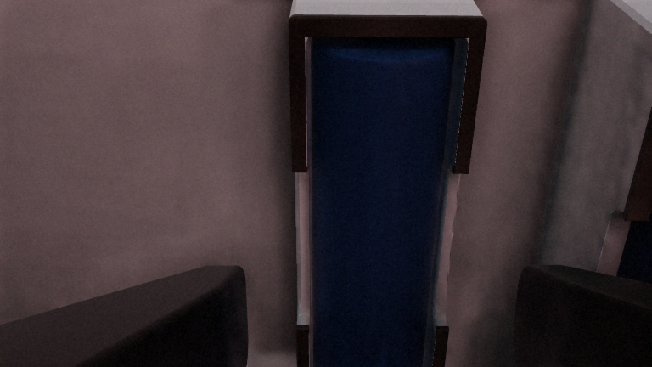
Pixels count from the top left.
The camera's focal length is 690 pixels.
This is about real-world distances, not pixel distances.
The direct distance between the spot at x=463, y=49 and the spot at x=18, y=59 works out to 5 cm.
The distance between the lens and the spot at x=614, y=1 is 7 cm.
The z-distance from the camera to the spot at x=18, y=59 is 8 cm.
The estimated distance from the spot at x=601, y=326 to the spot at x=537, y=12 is 4 cm.
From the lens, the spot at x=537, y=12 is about 8 cm away.
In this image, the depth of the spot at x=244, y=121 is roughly 8 cm.
